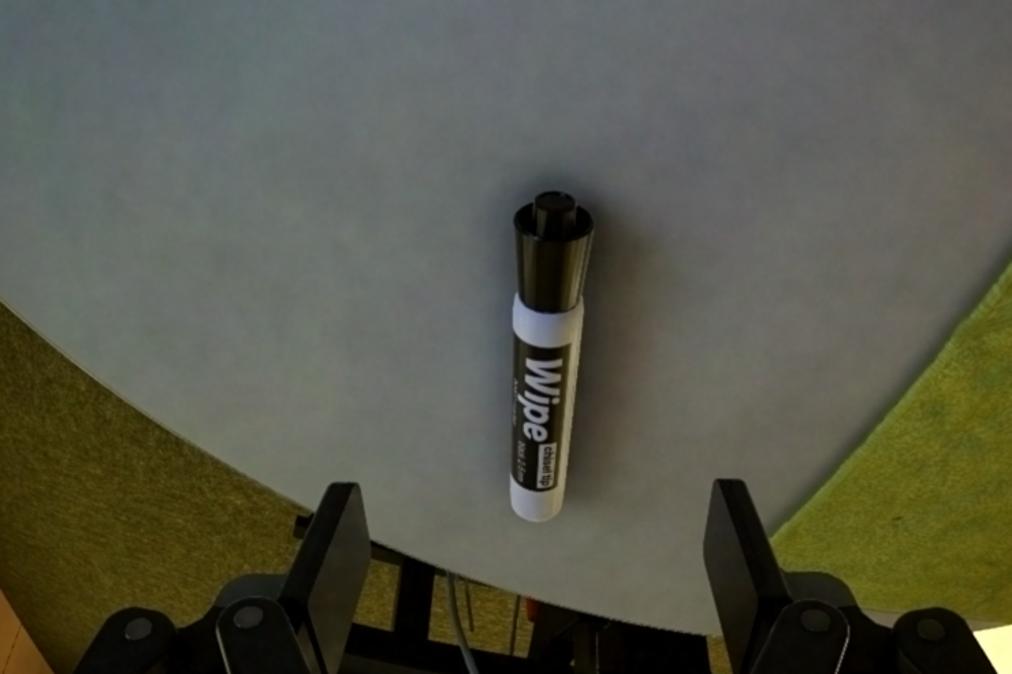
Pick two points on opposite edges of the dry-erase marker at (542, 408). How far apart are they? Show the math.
True span ≈ 1.8 cm
Endpoints: (511, 406), (572, 410)
Span in pixels = √((572 − 511)² + (410 − 406)²) = 61 px
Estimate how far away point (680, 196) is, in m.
0.167
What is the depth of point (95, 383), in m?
1.227
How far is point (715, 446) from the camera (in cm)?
23.2
